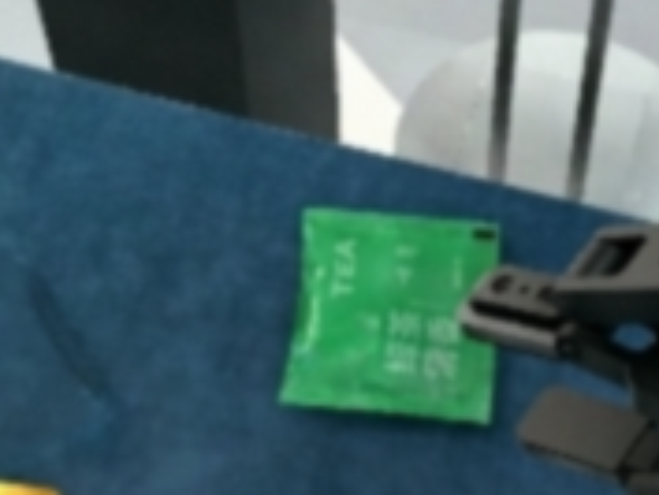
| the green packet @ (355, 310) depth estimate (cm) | 70.9 |
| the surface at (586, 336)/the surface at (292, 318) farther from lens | surface at (292, 318) |
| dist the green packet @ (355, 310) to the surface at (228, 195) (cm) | 8.9 |
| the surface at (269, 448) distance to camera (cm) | 68.3 |
